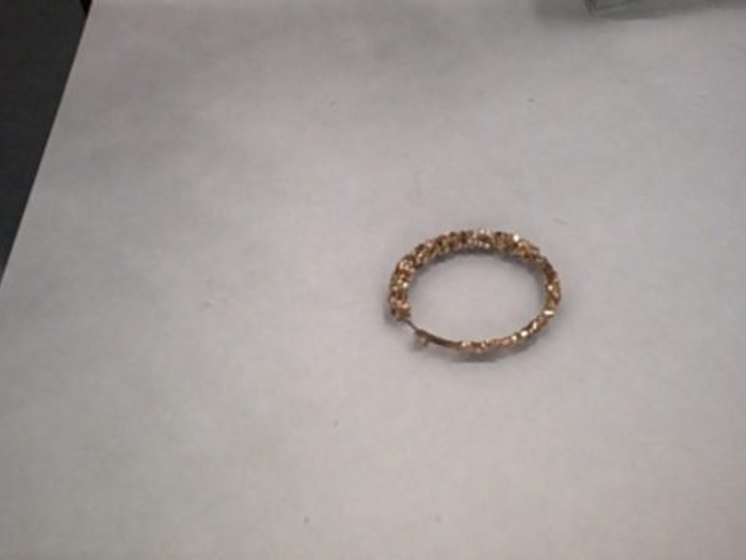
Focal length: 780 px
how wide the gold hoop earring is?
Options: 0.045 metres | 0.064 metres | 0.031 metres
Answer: 0.045 metres
